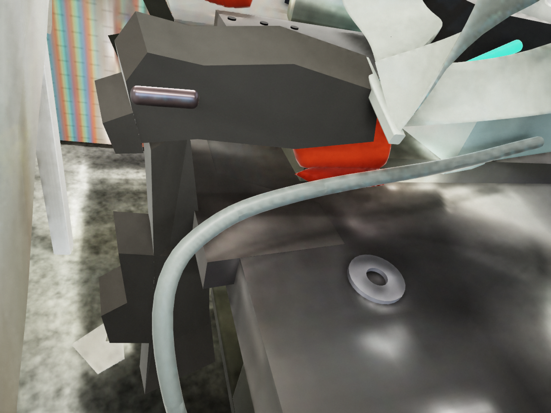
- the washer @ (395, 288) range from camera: 14 cm
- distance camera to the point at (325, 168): 16 cm
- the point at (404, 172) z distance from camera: 16 cm
